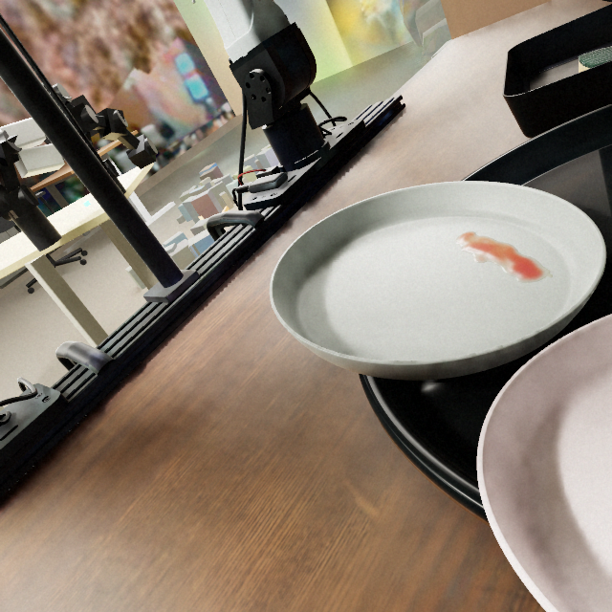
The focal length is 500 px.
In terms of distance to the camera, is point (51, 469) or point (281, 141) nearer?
point (51, 469)

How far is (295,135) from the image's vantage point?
0.591 metres

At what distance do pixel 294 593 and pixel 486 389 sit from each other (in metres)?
0.123

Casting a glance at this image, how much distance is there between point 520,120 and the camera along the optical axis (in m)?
0.432

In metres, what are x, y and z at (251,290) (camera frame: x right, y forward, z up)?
(-0.051, 0.466, 0.015)

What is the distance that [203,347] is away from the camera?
41.8cm

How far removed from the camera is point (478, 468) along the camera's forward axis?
15.7 cm

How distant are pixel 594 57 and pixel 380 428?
1.293 ft

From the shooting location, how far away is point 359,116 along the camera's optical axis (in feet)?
2.431

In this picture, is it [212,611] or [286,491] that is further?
[286,491]

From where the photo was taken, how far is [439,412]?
0.784ft

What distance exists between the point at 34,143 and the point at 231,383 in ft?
4.246

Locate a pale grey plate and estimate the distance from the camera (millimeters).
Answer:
(474, 294), 278 millimeters

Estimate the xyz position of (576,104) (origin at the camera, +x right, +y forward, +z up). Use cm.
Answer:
(22.0, 40.7, 16.4)

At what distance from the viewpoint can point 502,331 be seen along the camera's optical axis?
25.0 centimetres

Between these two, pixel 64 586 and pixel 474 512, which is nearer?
pixel 474 512

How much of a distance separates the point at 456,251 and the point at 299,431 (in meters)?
0.148

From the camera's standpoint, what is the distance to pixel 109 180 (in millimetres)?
452
